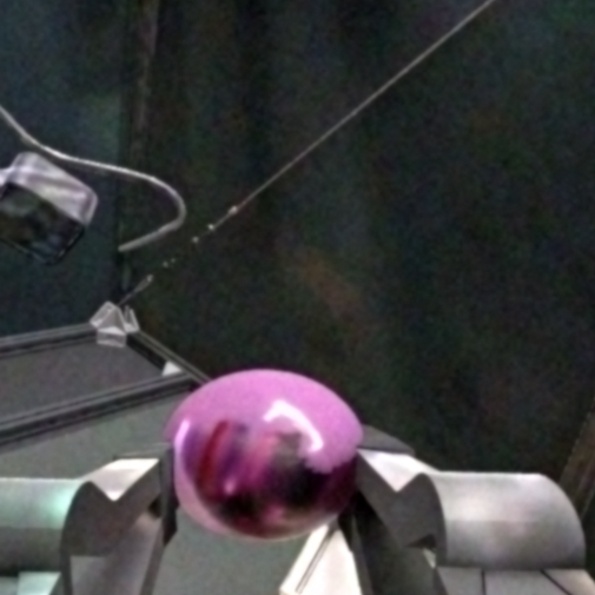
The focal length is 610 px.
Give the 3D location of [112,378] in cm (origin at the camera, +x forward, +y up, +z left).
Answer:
(73.3, -10.0, 22.6)

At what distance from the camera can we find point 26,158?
32.1cm

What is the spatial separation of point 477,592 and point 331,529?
298 mm

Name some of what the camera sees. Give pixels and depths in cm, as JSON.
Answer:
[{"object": "purple egg-shaped toy", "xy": [296, 469], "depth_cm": 12.0}]

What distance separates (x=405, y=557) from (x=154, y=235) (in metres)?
0.226

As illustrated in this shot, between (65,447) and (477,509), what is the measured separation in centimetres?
57.7

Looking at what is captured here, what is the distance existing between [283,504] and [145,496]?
0.027 meters

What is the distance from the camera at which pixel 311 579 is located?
1.122 ft

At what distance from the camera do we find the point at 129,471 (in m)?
0.116

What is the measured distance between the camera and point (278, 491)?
120 millimetres

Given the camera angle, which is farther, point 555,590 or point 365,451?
point 365,451

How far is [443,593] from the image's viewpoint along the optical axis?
7.6 cm

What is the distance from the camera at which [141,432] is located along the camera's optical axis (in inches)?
25.02

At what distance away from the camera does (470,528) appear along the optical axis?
0.265 ft

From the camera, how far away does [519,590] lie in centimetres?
7.7

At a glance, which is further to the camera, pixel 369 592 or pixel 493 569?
pixel 369 592

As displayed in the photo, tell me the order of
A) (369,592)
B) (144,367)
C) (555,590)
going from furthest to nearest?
(144,367) > (369,592) > (555,590)

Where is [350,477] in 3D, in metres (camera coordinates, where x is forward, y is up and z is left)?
(0.127, -0.038, -0.011)
